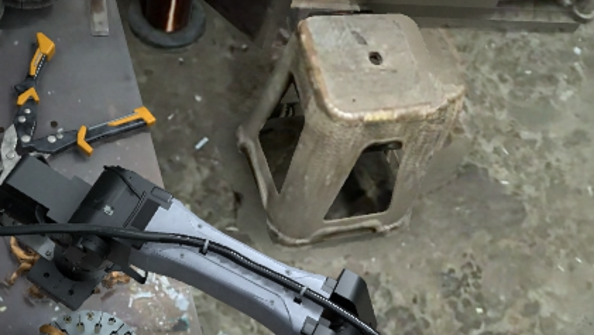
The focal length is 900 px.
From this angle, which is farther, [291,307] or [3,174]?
[3,174]

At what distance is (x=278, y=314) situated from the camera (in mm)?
814

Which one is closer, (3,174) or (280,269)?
(280,269)

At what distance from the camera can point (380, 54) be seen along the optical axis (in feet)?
5.90

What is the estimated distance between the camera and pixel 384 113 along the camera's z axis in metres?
1.73

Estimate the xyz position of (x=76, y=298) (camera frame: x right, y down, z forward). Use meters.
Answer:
(-0.231, 0.139, 0.968)

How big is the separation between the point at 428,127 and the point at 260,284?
1020 millimetres

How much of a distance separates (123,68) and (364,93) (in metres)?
0.56

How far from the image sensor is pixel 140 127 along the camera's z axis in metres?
1.28

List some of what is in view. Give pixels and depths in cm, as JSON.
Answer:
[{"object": "beige plastic stool", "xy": [359, 88], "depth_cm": 174.4}]

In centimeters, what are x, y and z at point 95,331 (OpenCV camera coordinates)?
(-23.4, 19.1, 106.6)

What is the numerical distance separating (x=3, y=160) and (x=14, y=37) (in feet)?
0.66

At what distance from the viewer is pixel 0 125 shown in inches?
49.30

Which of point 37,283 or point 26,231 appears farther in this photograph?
point 37,283

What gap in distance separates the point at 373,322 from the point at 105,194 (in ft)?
0.94

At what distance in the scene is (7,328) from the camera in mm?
1129

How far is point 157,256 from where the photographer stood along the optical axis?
81.9 cm

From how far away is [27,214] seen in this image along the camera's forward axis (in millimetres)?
881
